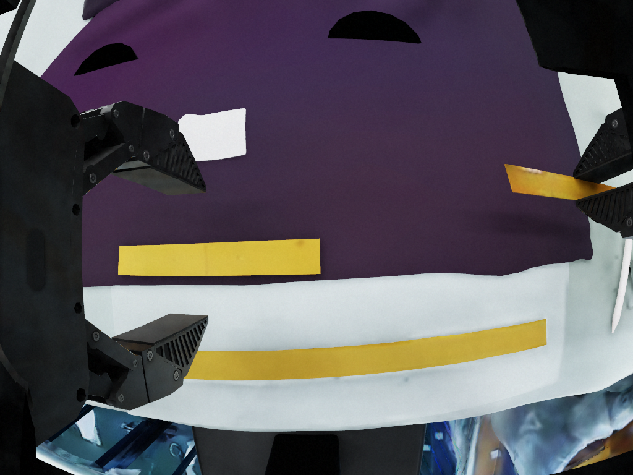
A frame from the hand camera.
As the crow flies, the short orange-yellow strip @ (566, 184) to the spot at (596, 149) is 33 mm.
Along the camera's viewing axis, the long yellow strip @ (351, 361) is 228 mm out.
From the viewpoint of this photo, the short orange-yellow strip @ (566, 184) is 168 mm away.
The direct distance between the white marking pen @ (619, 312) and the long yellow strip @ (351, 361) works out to 278 mm.
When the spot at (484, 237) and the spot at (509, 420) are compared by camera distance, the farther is the spot at (509, 420).
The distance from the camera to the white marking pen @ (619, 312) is 217 mm.
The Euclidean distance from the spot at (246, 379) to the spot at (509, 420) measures 604 mm.
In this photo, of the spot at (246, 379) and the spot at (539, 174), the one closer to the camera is the spot at (539, 174).
